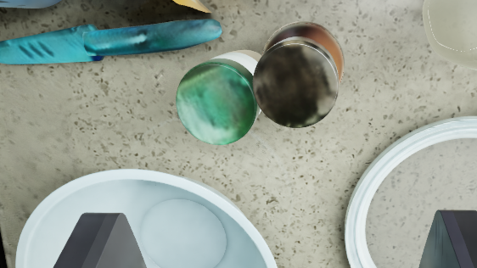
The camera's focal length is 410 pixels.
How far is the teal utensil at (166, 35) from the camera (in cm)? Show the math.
Actual span ≈ 10.0 cm
Edge pixels: (84, 46), (222, 29)
Span in the image = √((222 - 84)² + (46 - 29)²) = 139 px
Depth = focal length × actual span / span in the image = 410 × 10.0 / 139 = 29.5 cm
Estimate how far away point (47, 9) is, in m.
0.296
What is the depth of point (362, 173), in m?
0.333
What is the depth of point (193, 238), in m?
0.358
